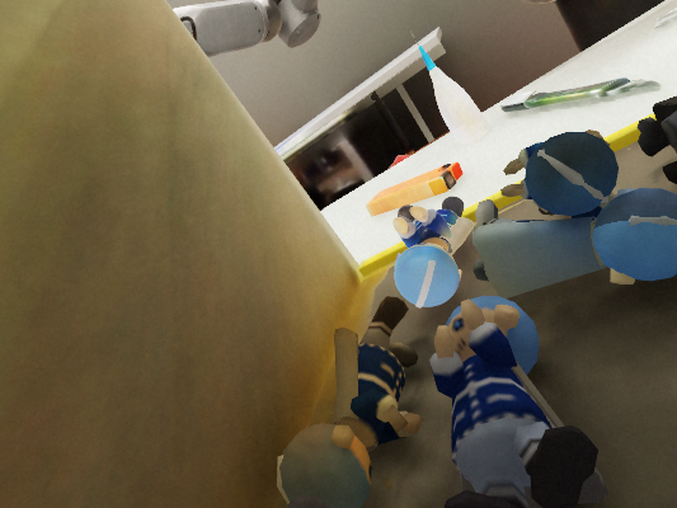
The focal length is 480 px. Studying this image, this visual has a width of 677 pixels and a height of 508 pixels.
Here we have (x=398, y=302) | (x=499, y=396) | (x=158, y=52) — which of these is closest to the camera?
(x=499, y=396)

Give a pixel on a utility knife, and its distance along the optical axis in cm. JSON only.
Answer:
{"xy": [541, 98], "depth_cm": 34.5}

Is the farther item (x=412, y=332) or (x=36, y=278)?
(x=412, y=332)

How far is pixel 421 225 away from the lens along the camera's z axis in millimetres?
208

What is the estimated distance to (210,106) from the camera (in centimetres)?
21.7

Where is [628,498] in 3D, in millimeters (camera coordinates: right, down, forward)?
(53, 45, 90)

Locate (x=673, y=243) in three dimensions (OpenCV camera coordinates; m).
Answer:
(0.079, -0.003, 0.117)

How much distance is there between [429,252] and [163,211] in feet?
0.32

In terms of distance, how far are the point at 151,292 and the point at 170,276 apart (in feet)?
0.04

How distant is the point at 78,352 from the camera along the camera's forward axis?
11.8cm

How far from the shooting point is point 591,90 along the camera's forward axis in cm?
29.7

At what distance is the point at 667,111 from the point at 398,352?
4.54 inches

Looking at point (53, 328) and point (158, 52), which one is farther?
point (158, 52)

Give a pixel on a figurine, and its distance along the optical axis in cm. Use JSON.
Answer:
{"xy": [363, 370], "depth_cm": 14.2}

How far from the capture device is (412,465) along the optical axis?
128mm

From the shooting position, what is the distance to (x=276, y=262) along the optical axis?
0.20 m

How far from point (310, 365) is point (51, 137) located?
0.12 metres

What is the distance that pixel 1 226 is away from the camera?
116 mm

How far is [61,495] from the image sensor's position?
0.10 m

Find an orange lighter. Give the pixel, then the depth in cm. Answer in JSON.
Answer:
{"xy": [432, 178], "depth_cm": 33.4}
